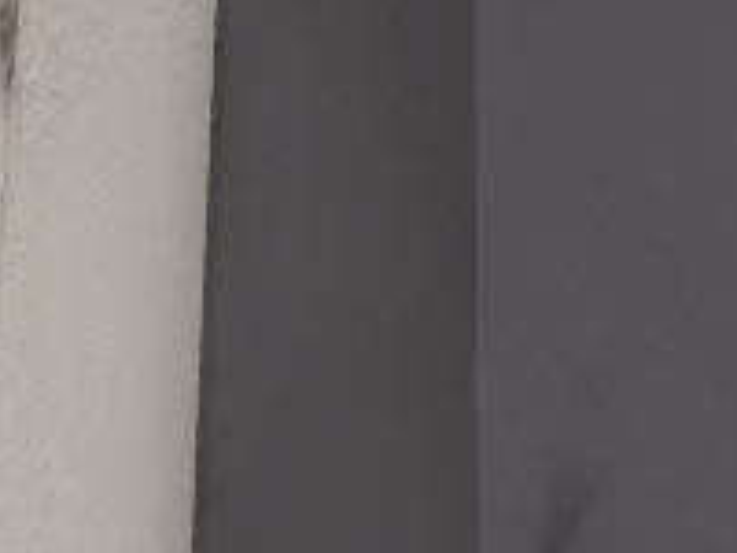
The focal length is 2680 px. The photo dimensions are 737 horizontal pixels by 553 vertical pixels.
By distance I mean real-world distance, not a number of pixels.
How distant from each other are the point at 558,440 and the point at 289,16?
20.0 centimetres

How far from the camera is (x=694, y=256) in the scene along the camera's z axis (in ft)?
0.699

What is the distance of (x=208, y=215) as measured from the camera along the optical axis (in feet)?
1.254

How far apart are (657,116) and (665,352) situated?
21 mm

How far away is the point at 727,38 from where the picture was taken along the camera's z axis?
224 mm

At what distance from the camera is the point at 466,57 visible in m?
0.378

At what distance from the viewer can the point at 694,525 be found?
20.2cm

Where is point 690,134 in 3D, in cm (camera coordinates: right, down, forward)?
(2.6, -1.2, 21.8)

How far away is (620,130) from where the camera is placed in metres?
0.217

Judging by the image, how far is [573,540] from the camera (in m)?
0.200

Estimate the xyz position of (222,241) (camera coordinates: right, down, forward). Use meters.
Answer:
(-0.020, -0.005, 0.379)

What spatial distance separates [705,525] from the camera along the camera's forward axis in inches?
7.98

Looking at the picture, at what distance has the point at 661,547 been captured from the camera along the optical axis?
201mm

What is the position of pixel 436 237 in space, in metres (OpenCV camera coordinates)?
(0.009, -0.005, 0.366)
